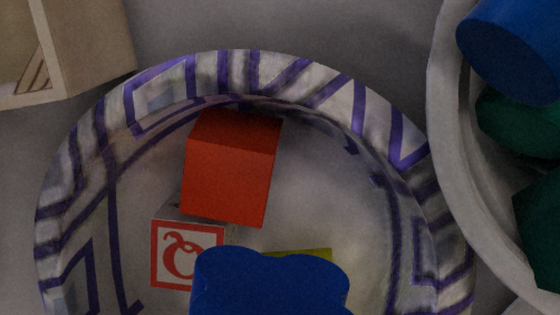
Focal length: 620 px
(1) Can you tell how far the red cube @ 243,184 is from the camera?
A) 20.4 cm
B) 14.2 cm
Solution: A
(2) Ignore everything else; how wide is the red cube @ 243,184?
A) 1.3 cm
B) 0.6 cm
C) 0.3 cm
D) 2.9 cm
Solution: D
